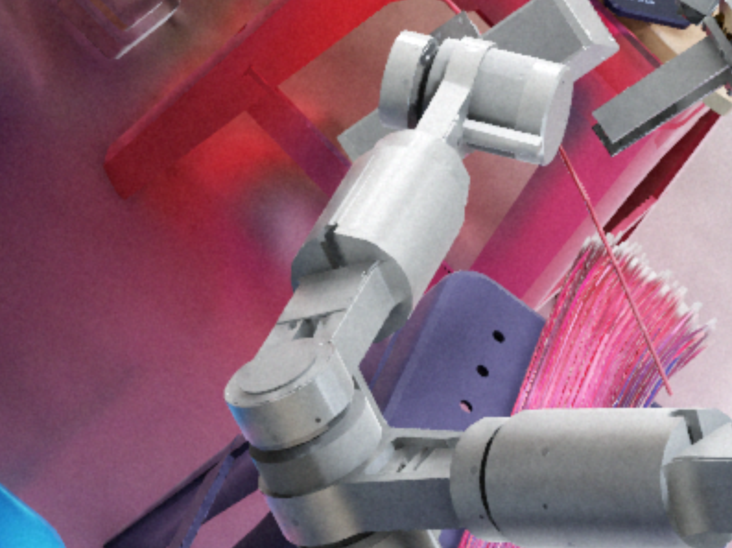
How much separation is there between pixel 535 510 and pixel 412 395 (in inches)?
38.13

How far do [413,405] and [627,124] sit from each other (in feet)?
1.28

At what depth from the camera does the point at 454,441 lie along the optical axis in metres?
2.85

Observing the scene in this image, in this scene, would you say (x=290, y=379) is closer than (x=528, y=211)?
Yes

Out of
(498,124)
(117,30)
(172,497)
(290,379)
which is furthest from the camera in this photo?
(117,30)

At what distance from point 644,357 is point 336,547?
97.1 cm

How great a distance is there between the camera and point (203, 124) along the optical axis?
4.30 metres

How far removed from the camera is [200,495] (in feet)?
13.01

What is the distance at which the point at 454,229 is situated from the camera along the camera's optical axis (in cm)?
299.8

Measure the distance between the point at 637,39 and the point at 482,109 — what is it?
3.432 feet

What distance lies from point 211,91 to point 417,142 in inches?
50.65

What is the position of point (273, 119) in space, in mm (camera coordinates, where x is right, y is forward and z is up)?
(-73, 4270, 123)

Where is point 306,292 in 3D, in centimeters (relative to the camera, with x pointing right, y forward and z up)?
(-3.2, 293.6, -1.0)

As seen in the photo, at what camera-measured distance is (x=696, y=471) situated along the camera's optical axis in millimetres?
2688

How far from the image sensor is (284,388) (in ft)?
9.34

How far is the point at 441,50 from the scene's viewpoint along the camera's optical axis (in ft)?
10.15

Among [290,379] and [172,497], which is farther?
[172,497]

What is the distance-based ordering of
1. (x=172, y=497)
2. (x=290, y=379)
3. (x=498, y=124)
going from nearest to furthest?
(x=290, y=379) < (x=498, y=124) < (x=172, y=497)

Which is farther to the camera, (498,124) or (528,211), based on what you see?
(528,211)

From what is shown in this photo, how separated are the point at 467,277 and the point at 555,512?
1.09 metres

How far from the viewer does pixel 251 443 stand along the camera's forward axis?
2.87 meters

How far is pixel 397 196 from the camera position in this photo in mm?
2965

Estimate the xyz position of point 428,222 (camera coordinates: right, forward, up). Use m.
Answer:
(0.035, 2.968, 0.029)
